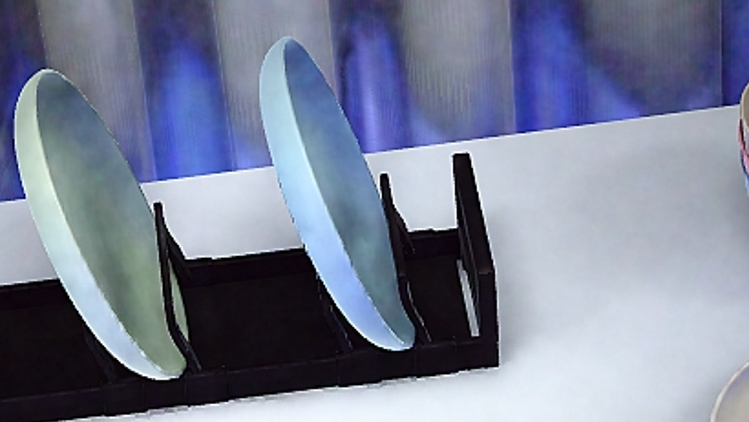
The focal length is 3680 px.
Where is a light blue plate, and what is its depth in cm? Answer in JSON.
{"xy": [351, 211], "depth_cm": 222.3}
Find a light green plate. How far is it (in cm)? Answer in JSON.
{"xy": [94, 245], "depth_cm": 217.5}
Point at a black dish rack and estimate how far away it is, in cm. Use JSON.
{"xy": [245, 327], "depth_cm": 220.5}
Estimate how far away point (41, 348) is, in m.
2.210
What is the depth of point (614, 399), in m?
2.135
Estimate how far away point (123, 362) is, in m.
2.101
